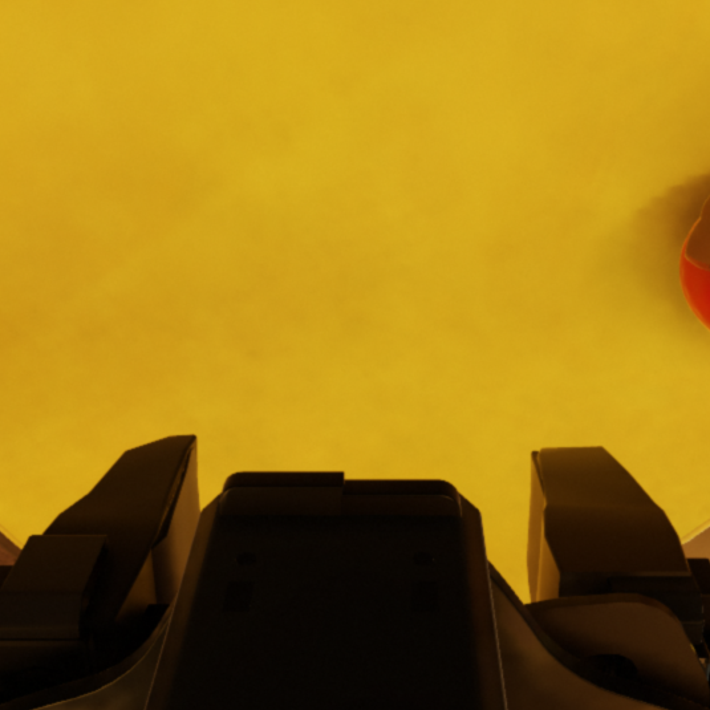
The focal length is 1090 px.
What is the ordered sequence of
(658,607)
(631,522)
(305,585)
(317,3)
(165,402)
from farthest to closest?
(165,402)
(317,3)
(631,522)
(658,607)
(305,585)

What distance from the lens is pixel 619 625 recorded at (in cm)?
12.5

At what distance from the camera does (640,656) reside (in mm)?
127

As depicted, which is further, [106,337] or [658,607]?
[106,337]

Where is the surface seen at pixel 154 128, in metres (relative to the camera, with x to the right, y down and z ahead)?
(-0.047, -0.053, 0.255)

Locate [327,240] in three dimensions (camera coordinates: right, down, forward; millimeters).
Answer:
(-7, -28, 264)

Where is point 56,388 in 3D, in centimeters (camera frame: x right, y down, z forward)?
(-7.9, 0.9, 29.3)

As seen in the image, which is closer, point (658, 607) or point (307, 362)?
point (658, 607)

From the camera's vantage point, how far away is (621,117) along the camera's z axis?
0.242 meters

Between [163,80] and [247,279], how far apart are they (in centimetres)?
5.2

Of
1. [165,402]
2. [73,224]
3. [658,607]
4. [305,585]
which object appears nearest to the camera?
[305,585]

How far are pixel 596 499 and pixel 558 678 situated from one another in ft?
0.132

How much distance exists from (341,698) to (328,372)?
0.198 metres

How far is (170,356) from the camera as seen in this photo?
11.21 inches

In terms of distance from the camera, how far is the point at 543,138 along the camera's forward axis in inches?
9.68

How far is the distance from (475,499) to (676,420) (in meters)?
0.057

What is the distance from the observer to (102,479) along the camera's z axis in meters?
0.164

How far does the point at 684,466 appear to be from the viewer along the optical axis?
0.283 meters

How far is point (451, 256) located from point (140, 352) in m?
0.085

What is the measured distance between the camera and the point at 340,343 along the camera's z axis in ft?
0.910

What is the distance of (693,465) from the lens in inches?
11.13

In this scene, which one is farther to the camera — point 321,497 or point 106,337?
point 106,337

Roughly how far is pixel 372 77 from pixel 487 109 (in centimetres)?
2.7
